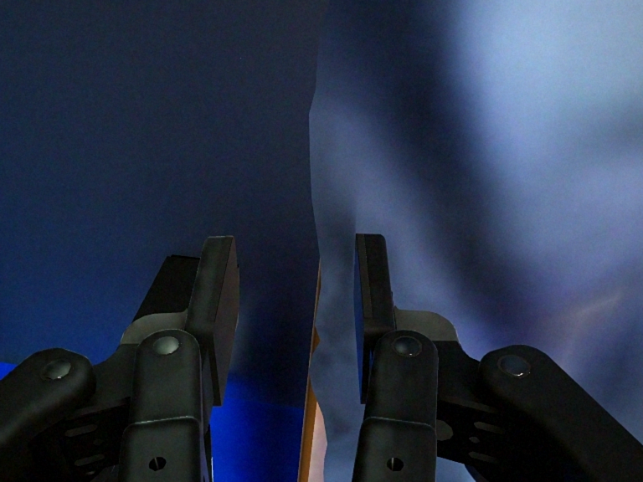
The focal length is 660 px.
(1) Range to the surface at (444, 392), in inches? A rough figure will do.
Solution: 5 inches
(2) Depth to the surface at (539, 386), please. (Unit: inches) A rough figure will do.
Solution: 4 inches
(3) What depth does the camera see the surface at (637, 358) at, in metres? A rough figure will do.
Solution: 0.18 metres
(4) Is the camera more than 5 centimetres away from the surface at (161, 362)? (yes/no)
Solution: yes
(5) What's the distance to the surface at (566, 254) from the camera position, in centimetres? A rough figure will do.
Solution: 16 centimetres
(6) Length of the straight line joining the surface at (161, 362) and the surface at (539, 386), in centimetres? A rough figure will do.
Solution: 7 centimetres
